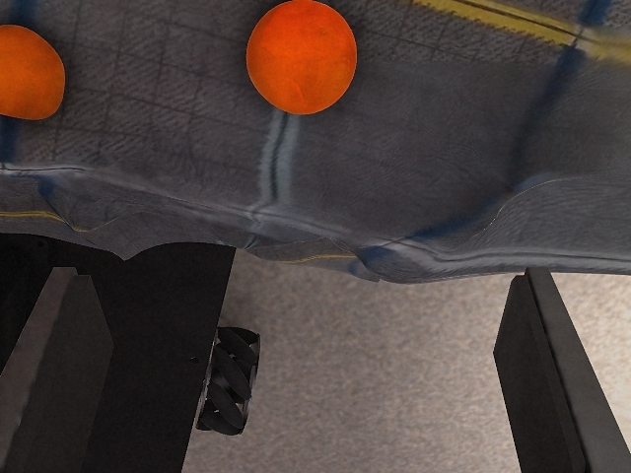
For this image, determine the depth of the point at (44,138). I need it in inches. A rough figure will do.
11 inches
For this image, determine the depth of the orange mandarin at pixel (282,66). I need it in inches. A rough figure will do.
9 inches
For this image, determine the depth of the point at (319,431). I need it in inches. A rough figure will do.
49 inches
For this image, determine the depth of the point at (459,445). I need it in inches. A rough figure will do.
50 inches
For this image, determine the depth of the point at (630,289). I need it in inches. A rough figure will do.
43 inches
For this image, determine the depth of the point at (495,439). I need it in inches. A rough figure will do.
50 inches
